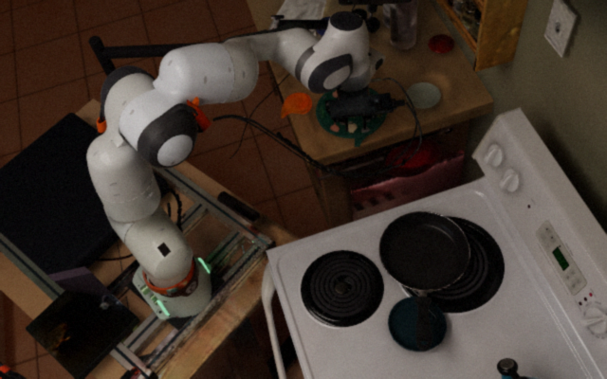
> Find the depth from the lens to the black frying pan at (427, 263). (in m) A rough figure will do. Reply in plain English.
Its depth is about 1.5 metres.
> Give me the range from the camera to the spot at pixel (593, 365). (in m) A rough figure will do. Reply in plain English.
Approximately 1.3 metres.
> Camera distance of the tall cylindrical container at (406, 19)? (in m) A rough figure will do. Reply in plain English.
Its depth is about 1.8 metres.
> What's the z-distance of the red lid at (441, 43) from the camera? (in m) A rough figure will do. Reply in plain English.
The camera is 1.8 metres from the red lid at (441, 43).
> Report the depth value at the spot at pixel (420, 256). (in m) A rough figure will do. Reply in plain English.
Around 1.5 metres.
